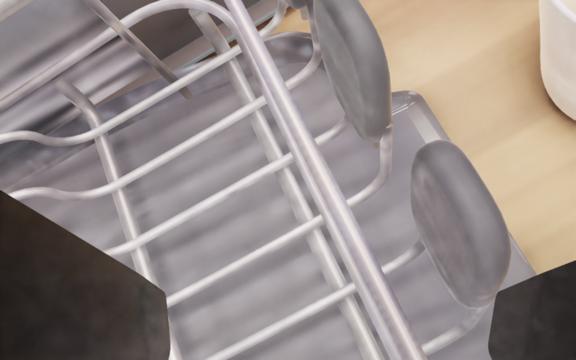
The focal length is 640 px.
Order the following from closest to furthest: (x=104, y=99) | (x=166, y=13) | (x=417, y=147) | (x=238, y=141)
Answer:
(x=417, y=147), (x=238, y=141), (x=166, y=13), (x=104, y=99)

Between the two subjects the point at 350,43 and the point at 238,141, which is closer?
the point at 350,43

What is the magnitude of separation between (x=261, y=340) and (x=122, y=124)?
0.148 meters

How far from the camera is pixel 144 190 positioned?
312 millimetres

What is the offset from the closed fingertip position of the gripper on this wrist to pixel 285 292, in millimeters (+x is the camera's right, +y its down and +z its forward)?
(-8, 25, 167)

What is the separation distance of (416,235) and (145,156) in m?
0.140

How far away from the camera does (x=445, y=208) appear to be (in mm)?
151

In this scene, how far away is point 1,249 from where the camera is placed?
1.90 inches

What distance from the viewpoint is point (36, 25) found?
0.862 feet

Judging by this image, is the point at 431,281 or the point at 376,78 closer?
the point at 376,78

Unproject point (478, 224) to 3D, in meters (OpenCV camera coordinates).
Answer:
(0.042, 0.010, 0.141)

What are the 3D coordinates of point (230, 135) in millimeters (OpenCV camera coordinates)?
(-28, -22, 310)

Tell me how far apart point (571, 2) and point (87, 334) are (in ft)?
0.903

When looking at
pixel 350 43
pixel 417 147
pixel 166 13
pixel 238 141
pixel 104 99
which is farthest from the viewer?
pixel 104 99

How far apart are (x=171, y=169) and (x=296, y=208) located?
85 millimetres

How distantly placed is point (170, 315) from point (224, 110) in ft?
0.334

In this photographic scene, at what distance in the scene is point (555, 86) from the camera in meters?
0.268

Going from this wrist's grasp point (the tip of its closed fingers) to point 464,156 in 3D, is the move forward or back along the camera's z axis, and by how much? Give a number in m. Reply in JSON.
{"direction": "forward", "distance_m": 0.043}

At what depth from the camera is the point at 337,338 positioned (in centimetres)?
25.9

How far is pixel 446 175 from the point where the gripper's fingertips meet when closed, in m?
0.056

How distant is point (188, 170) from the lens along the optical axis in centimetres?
30.9

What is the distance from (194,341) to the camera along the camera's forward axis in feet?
0.902

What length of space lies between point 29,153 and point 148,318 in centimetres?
26.2

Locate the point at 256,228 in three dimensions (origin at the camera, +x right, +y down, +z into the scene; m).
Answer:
(-0.014, 0.022, 0.287)

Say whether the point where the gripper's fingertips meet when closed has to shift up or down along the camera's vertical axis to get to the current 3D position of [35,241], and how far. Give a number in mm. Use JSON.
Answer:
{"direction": "up", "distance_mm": 17}

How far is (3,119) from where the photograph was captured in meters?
0.294
